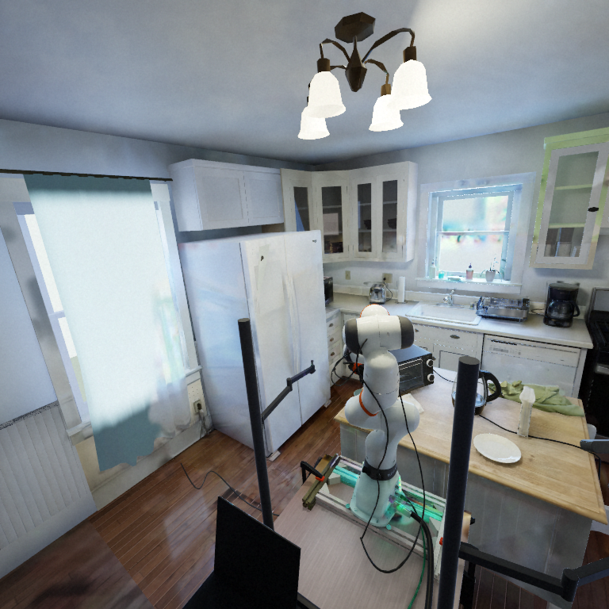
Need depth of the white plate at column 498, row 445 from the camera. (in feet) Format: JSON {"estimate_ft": 4.4}
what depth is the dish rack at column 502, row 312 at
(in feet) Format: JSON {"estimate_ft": 8.8}
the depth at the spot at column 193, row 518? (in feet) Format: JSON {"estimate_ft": 6.8}
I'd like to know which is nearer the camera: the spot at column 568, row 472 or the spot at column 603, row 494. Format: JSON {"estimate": "spot at column 568, row 472"}
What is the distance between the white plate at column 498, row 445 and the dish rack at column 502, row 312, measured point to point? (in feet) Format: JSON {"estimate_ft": 5.6}
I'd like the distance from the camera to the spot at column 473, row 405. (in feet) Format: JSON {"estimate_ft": 1.9}
